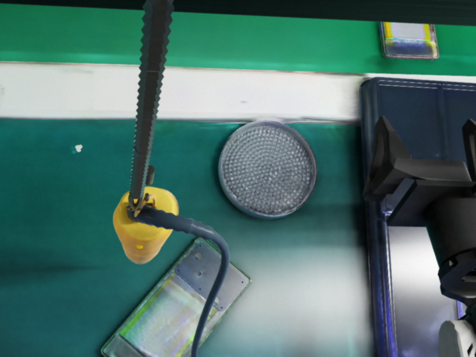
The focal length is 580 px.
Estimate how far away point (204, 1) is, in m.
0.203
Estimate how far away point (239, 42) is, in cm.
75.0
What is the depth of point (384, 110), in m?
0.711
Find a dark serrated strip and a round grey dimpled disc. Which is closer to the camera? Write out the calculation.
Dark serrated strip: at (152, 74), depth: about 17.2 cm
Round grey dimpled disc: at (249, 160), depth: about 69.6 cm
Depths: 17.2 < 69.6
Answer: dark serrated strip
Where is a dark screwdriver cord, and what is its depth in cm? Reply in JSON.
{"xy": [165, 219], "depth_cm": 34.4}
